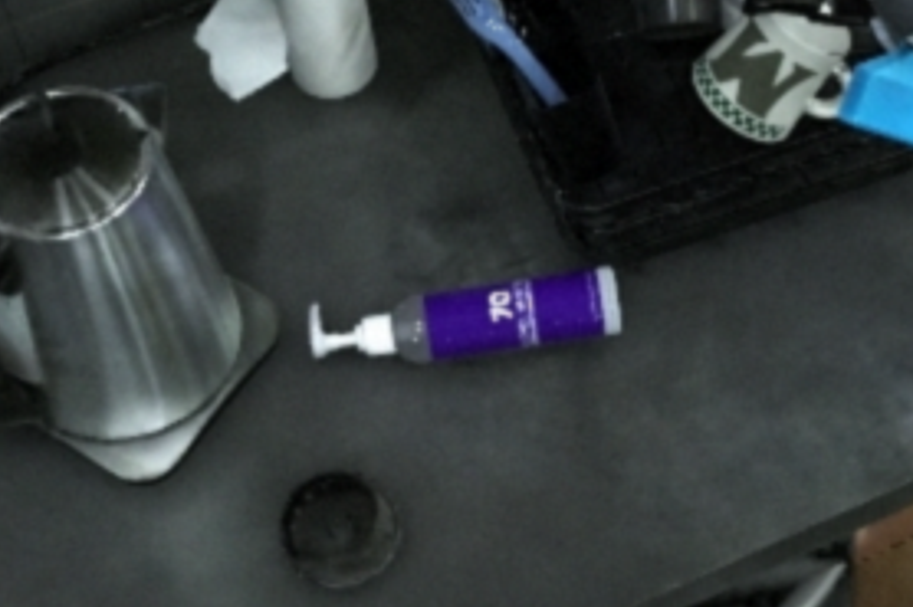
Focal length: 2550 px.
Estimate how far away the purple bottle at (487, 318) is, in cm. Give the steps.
Real size ~ 15.6 cm
Edge pixels: (391, 333), (616, 299)
Size in pixels = sqrt((616 - 391)**2 + (333 - 299)**2) = 228 px
Depth = focal length * real size / size in pixels = 2550 * 15.6 / 228 = 174.5 cm
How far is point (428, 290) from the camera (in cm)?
181.4
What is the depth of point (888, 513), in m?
1.747
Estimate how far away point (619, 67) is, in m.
1.913
